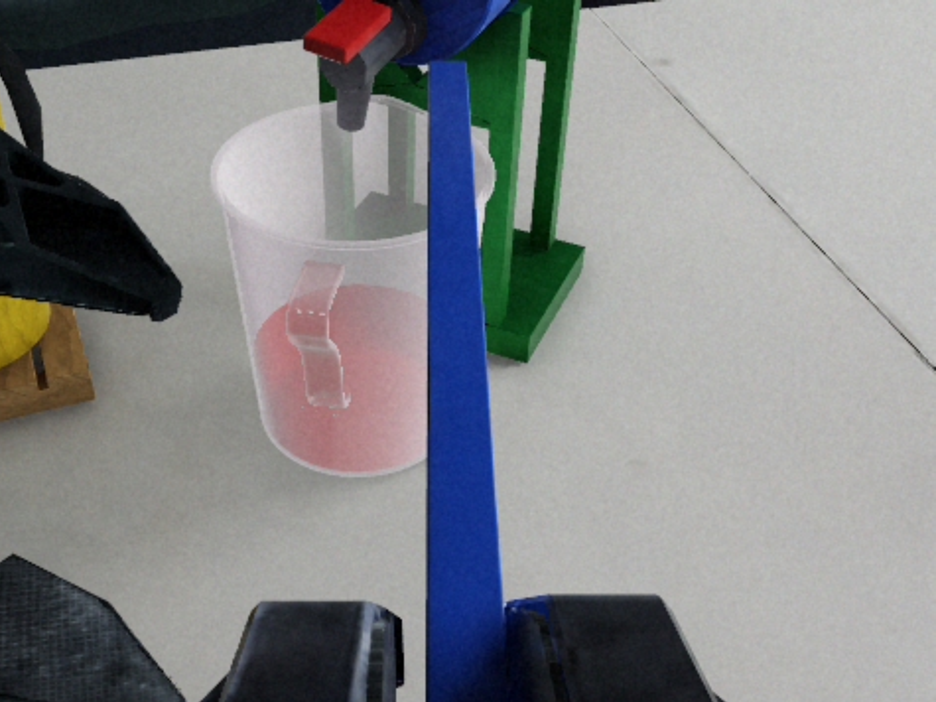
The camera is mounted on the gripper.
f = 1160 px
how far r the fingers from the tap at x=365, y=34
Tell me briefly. 9.3 in.
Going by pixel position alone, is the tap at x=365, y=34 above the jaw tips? Yes.
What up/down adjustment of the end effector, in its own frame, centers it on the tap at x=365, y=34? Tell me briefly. You'd move 2.8 in up.
